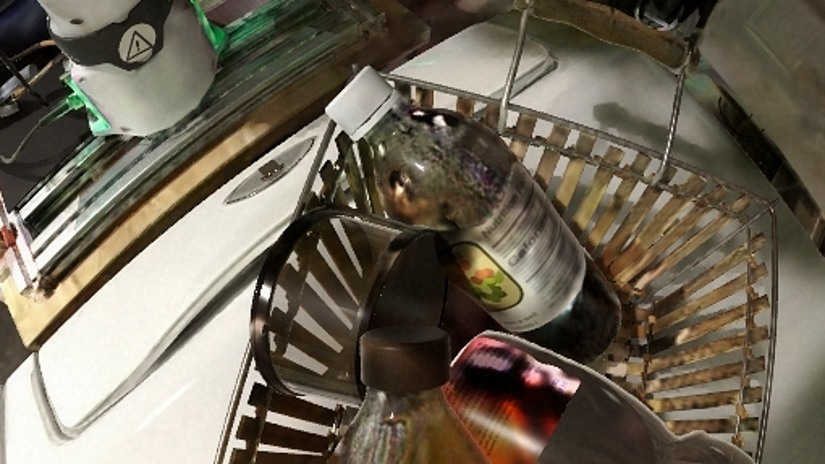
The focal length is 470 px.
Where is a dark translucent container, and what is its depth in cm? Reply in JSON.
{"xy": [332, 295], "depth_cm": 16.6}
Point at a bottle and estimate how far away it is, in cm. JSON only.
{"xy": [497, 248], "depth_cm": 20.2}
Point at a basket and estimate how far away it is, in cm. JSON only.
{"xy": [652, 42], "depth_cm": 20.8}
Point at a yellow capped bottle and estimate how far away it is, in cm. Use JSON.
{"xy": [586, 435], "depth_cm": 18.2}
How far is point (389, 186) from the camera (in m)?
0.202
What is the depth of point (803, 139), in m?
1.157
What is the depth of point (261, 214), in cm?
33.6
